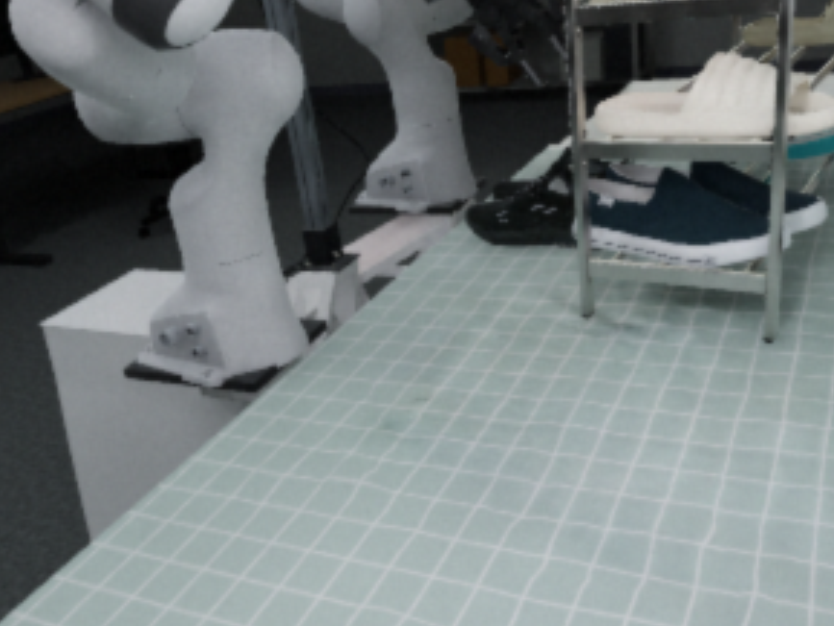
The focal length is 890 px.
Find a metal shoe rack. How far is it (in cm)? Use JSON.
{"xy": [630, 12], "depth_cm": 90.9}
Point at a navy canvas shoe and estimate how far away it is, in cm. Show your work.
Location: (685, 212)
Opposite edges: (670, 265), (684, 176)
Size in the image = √((684 - 670)² + (265 - 176)²) = 90 px
Physical size ≈ 10.6 cm
Distance = focal length · physical size / size in the image = 890 · 10.6 / 90 = 104.8 cm
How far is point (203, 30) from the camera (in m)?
0.67
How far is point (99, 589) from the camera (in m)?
0.76
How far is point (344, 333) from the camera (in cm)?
115.8
